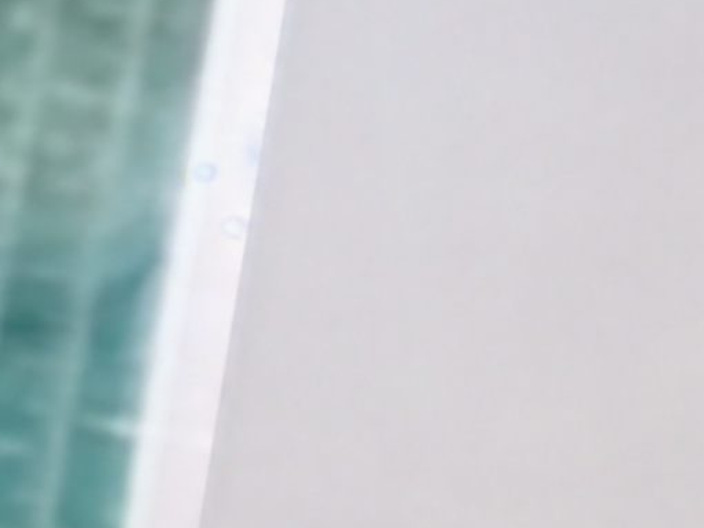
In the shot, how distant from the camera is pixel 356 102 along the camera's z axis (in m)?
0.21

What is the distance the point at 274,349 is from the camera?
20.8 centimetres

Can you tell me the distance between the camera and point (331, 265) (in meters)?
0.21

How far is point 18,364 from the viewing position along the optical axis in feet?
0.67

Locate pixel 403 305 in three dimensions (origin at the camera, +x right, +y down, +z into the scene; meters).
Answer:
(0.007, 0.006, 0.210)

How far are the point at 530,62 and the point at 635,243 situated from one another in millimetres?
29

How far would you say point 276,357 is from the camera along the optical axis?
20.8cm

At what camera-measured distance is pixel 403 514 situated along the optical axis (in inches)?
8.19

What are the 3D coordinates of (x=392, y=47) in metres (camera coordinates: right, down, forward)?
(0.006, -0.030, 0.213)

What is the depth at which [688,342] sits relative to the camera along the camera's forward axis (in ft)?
0.70

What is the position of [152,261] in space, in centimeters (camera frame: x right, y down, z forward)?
(-2.7, 0.0, 20.6)

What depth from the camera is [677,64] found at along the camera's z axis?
21.6cm

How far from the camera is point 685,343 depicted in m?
0.21
